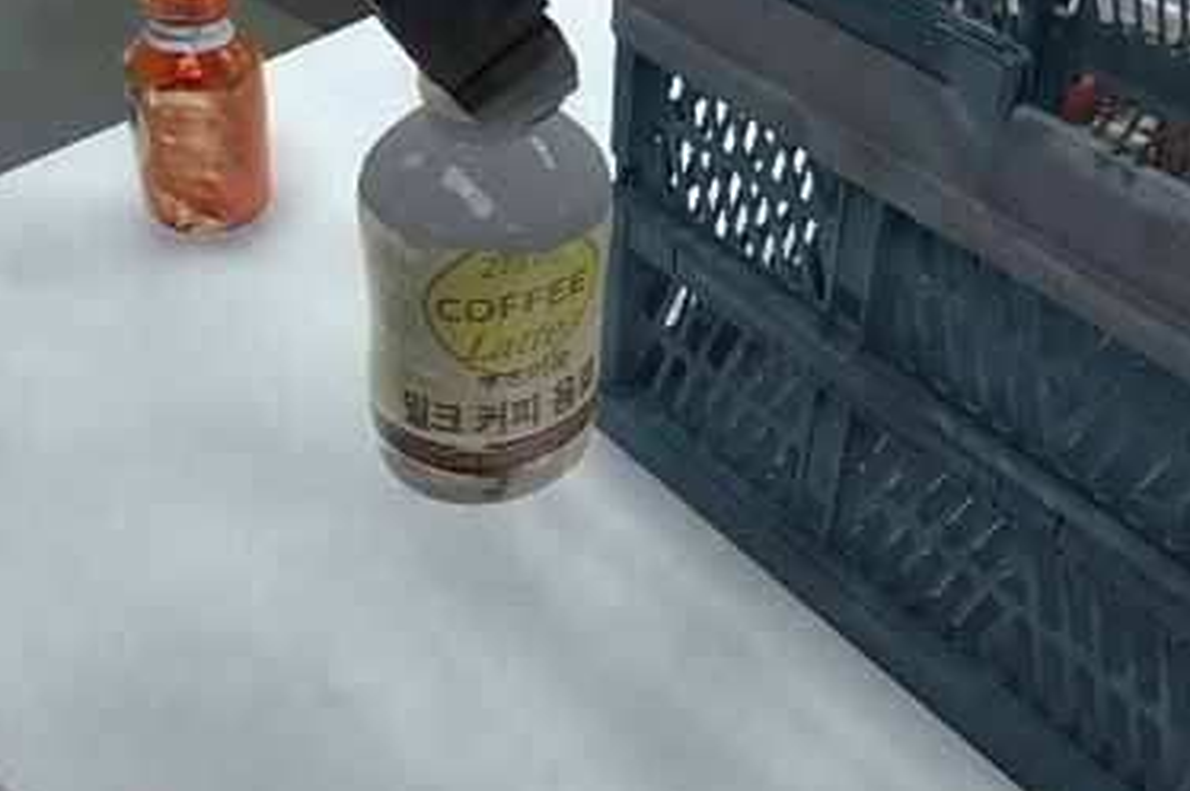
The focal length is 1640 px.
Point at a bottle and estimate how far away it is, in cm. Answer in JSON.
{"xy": [483, 330], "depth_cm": 38.4}
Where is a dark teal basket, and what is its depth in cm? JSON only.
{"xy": [1178, 620], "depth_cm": 49.3}
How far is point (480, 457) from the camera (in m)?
0.41
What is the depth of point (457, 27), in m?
0.32
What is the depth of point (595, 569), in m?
0.64
